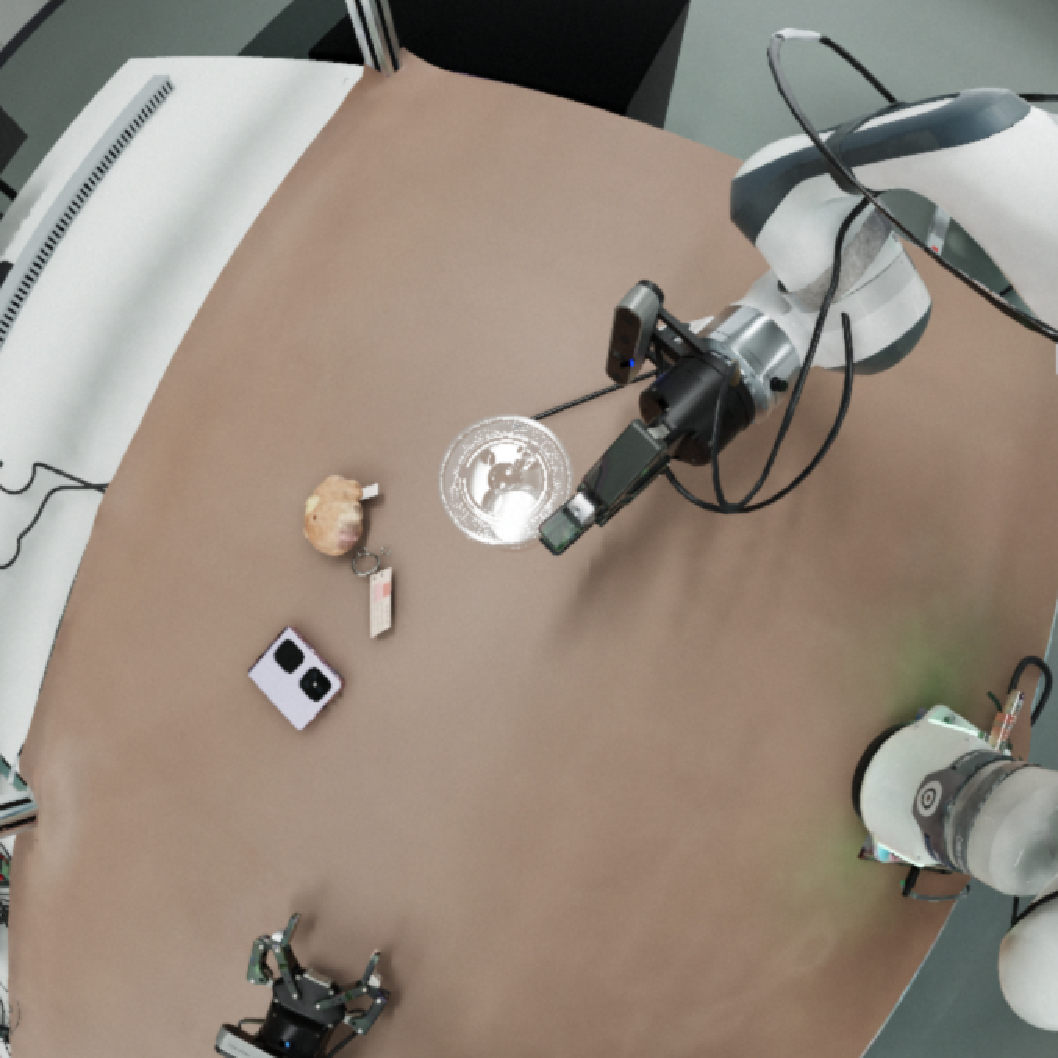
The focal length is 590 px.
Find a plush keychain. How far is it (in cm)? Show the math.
Pixel: (343, 510)
Edge pixels: (320, 549), (348, 480)
Size in pixels = sqrt((348 - 320)^2 + (549 - 480)^2) = 74 px
True size ≈ 7.6 cm
Depth = focal length * true size / size in pixels = 590 * 7.6 / 74 = 60.6 cm
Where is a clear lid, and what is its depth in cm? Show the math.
Pixel: (552, 469)
Edge pixels: (462, 533), (544, 425)
Size in pixels = sqrt((544 - 462)^2 + (533 - 425)^2) = 136 px
True size ≈ 10.1 cm
Depth = focal length * true size / size in pixels = 590 * 10.1 / 136 = 43.8 cm
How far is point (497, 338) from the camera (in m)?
0.643
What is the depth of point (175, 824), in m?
0.530
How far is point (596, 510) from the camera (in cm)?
40.6
